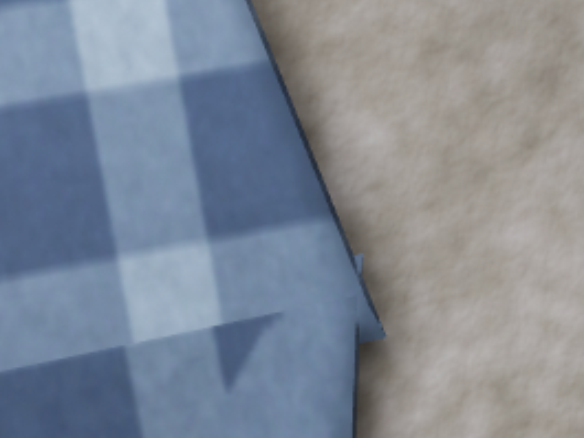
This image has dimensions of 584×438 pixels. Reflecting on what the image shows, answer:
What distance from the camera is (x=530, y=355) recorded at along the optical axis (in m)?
0.258

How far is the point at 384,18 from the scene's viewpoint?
250 mm

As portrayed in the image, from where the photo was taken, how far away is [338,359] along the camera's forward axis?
247 millimetres

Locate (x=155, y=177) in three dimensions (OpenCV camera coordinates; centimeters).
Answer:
(-2.0, -0.6, 23.9)

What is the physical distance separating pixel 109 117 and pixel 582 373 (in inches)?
3.46

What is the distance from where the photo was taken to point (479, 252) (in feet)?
0.837

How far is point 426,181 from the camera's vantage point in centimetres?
25.3

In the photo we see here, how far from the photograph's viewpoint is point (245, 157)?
242 mm

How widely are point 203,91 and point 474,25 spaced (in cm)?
4.5

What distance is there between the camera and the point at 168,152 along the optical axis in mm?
239

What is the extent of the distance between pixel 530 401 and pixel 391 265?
0.108 feet

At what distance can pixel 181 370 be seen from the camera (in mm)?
242

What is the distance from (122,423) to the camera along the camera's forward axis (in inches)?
9.47

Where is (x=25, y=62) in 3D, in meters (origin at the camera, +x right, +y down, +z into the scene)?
(-0.039, -0.023, 0.234)

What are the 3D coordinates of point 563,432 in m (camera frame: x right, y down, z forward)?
(0.045, 0.035, 0.260)
